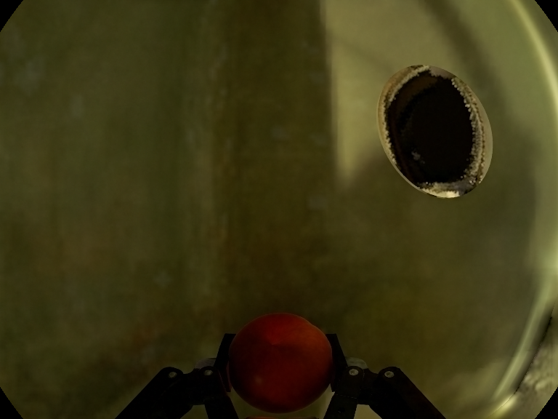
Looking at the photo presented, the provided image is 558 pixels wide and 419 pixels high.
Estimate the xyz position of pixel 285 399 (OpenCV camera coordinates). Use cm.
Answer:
(0.3, 9.6, 8.7)

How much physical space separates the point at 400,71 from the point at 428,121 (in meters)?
0.045

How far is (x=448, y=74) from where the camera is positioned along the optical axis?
12.9cm

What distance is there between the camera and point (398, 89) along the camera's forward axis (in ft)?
0.461

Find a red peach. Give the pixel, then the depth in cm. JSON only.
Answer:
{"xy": [270, 372], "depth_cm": 9.3}

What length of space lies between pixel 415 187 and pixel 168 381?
194 mm

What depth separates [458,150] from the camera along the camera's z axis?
0.135 metres

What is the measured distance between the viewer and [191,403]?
0.272 feet

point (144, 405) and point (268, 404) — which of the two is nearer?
point (144, 405)

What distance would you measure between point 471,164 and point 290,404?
204 millimetres

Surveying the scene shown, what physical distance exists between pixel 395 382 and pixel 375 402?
0.019m

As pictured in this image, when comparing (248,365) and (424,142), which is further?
(424,142)

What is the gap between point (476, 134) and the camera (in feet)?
0.423

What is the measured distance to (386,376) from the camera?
8.4cm

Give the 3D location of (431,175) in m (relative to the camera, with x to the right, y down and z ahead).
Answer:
(0.112, -0.025, 0.140)

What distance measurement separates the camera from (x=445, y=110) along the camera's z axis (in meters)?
0.135

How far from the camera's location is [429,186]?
0.462ft

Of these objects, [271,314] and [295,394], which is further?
[271,314]
